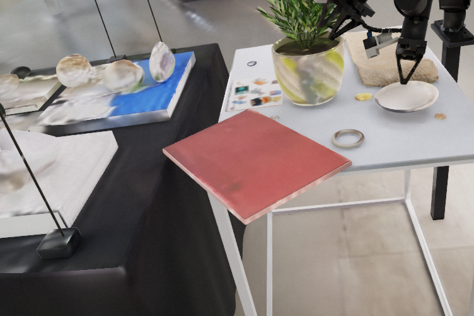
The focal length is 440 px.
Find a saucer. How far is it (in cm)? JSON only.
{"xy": [407, 101], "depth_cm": 101.7}
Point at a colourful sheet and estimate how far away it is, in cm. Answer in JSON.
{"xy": [263, 94], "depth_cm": 125.1}
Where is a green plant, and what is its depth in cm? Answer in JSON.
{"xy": [299, 64], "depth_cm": 105.1}
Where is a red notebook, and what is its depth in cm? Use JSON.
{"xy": [249, 156], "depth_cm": 96.8}
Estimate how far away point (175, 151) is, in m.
1.040
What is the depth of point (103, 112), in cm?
130.8
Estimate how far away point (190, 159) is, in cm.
99.9
